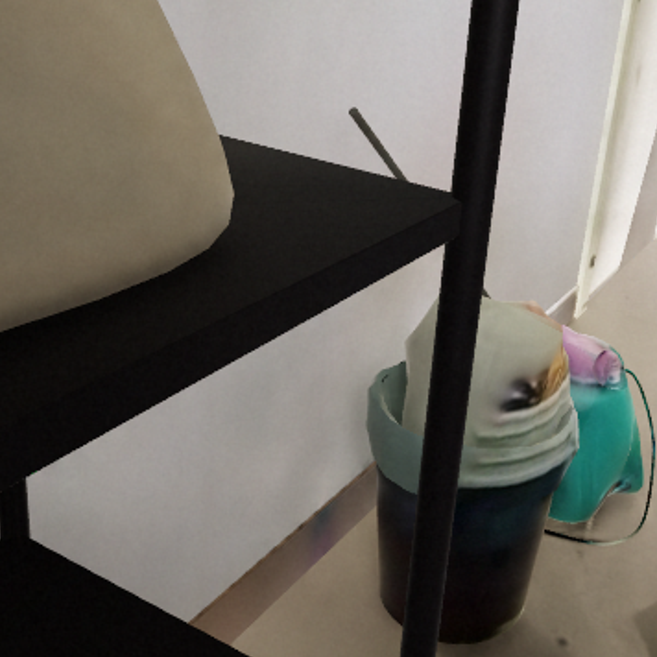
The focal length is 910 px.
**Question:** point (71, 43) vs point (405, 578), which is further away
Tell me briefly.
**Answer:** Point (405, 578) is further away.

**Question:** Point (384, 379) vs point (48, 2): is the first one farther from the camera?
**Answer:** Yes.

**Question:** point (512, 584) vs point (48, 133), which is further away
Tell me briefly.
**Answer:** The farther one is point (512, 584).

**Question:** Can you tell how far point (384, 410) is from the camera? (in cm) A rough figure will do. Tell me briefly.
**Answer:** I'd estimate 120 cm.

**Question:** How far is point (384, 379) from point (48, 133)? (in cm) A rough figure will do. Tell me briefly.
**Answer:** I'd say 107 cm.

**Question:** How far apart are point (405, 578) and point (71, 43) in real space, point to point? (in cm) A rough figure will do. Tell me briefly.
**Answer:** 112 cm or so.

